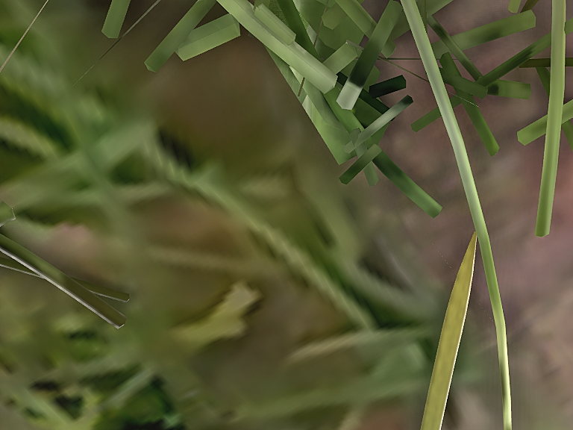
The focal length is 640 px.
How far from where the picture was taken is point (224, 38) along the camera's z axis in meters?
0.17

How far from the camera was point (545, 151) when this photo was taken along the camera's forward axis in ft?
0.59

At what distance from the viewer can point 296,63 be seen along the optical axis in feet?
0.56

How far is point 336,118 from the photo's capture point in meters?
0.19

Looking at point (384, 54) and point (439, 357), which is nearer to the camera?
point (384, 54)

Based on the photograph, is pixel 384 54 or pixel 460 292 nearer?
pixel 384 54

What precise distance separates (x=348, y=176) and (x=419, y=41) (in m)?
0.04

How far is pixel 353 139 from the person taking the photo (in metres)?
0.18

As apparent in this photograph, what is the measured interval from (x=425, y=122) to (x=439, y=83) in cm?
2.2

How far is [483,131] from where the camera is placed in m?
0.19

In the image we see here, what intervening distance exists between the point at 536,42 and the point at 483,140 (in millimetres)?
33

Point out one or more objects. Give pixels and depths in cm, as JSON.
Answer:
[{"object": "loose leaf", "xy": [460, 290], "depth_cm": 21.8}]

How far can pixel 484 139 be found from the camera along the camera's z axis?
19.5 cm

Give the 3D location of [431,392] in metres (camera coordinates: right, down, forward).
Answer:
(0.053, 0.064, 0.232)

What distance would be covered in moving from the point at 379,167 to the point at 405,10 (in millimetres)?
47

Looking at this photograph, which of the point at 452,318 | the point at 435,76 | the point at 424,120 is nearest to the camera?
the point at 435,76

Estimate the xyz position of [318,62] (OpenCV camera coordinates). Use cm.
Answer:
(0.9, -4.1, 17.2)

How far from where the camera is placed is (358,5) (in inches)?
6.86
